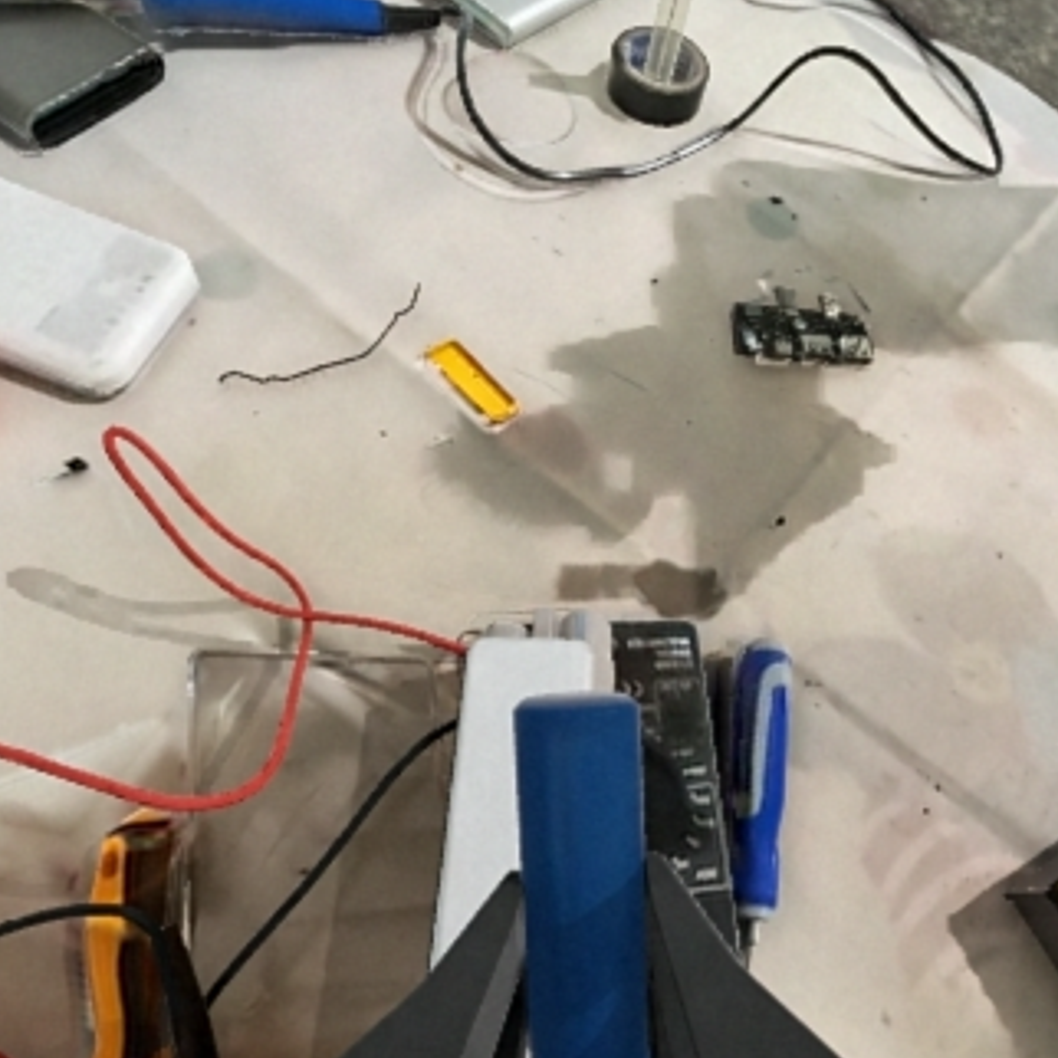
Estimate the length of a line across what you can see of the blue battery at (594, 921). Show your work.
Physical size: about 1.7 cm
Edge pixels: (526, 924), (643, 919)
Size in pixels = sqrt((643 - 526)^2 + (924 - 919)^2) = 117 px
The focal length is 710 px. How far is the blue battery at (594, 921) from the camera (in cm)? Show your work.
Depth = focal length * physical size / size in pixels = 710 * 1.7 / 117 = 10.3 cm
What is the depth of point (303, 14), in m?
0.326
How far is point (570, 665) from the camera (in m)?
0.194
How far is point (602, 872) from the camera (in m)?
0.097
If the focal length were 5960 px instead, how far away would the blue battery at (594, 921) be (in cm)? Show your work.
Depth = focal length * physical size / size in pixels = 5960 * 1.7 / 117 = 86.6 cm
